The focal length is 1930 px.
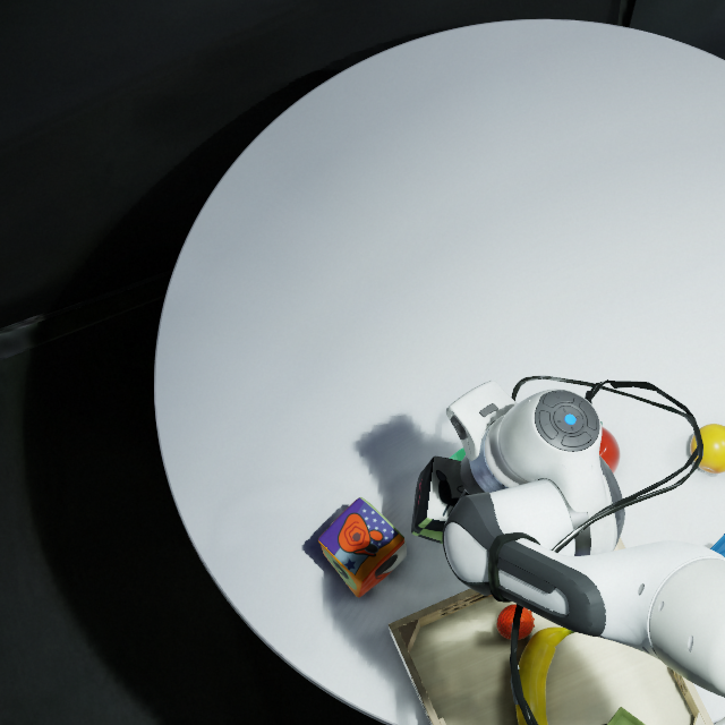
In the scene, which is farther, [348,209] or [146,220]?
[146,220]

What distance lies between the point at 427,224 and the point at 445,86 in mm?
207

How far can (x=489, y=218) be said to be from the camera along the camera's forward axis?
2552mm

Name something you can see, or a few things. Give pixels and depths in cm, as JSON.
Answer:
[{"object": "colourful toy cube", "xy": [381, 544], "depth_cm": 232.5}]

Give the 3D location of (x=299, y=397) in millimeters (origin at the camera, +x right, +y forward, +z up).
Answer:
(-81, 2481, -45)

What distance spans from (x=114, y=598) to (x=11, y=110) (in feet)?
2.92

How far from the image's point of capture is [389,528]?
91.83 inches

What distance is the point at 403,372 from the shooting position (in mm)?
2484

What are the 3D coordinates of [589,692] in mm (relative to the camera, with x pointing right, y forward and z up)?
(274, 2322, -398)

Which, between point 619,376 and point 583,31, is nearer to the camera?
point 619,376

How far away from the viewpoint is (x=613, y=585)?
1747mm

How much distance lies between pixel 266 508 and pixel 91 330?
3.316 feet

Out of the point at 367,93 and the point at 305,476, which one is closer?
the point at 305,476

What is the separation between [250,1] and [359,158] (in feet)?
0.90

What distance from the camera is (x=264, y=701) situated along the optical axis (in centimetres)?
309.4

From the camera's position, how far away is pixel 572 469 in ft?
6.26

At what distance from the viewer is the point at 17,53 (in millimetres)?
2562

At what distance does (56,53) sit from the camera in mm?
2595
